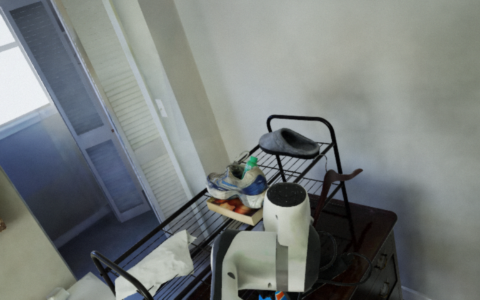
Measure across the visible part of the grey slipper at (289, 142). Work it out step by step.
Physical span ≈ 9.5 cm
Endpoints: (287, 156), (291, 130)
Span in the image = √((291 − 287)² + (156 − 130)²) = 26 px
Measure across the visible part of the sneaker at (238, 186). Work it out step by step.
Physical span ≈ 14.7 cm
Endpoints: (225, 167), (253, 208)
Span in the image = √((253 − 225)² + (208 − 167)²) = 50 px
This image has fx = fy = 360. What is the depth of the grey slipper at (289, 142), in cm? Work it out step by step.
Depth = focal length × physical span ÷ span in the image = 360 × 9.5 ÷ 26 = 131.5 cm
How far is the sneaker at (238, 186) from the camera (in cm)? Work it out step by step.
Depth = focal length × physical span ÷ span in the image = 360 × 14.7 ÷ 50 = 105.8 cm
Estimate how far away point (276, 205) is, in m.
0.608
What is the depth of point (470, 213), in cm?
140.7
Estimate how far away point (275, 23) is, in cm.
156.3
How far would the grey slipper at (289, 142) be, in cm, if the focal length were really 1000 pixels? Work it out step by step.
Depth = focal length × physical span ÷ span in the image = 1000 × 9.5 ÷ 26 = 365.4 cm
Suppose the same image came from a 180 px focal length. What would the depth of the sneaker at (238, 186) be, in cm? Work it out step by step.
Depth = focal length × physical span ÷ span in the image = 180 × 14.7 ÷ 50 = 52.9 cm
